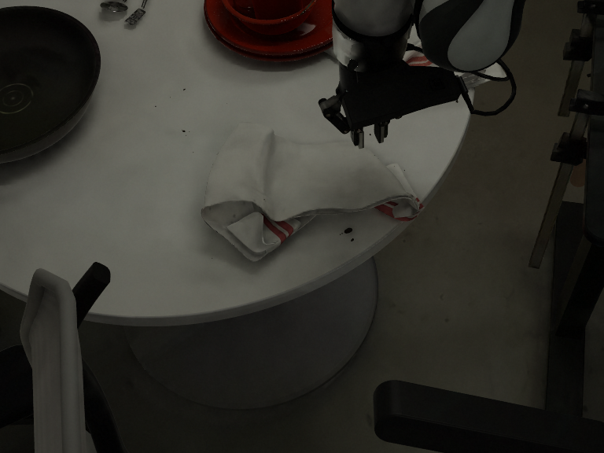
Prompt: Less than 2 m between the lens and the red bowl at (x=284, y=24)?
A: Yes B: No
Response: A

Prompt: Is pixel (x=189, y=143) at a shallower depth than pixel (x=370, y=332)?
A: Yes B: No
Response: A

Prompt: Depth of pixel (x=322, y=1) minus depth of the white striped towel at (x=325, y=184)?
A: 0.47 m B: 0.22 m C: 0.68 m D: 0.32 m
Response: B

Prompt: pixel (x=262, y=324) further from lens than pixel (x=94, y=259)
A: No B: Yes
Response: B

